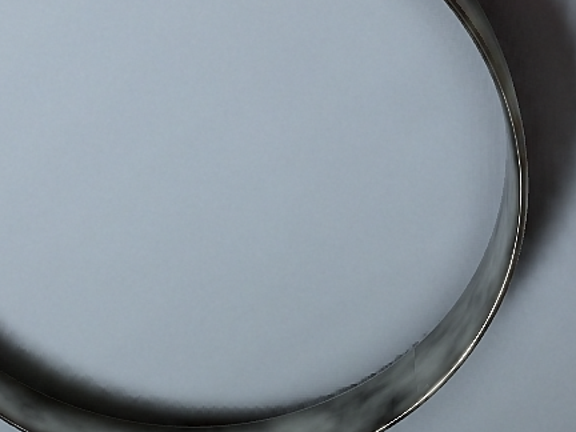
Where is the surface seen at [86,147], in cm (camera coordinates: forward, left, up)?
(15.4, 1.9, 0.6)

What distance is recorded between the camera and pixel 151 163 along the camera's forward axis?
15.5cm

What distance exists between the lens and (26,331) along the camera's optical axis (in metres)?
0.163

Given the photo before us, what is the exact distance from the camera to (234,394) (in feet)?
0.549

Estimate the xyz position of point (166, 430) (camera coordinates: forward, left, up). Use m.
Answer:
(0.167, 0.013, -0.022)

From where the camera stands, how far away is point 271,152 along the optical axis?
0.155 meters

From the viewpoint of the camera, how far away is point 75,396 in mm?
167

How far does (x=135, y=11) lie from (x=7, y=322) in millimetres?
36

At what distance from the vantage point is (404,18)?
14.8 cm

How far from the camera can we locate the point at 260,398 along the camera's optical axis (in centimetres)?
16.8

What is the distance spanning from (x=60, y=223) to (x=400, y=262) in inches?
1.32

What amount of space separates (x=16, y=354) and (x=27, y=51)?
3.3 cm

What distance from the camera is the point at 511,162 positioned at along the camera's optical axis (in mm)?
146

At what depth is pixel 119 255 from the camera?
6.28 inches

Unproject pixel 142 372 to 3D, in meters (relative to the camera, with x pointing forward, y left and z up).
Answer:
(0.166, 0.015, -0.016)

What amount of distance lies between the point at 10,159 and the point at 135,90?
14 mm
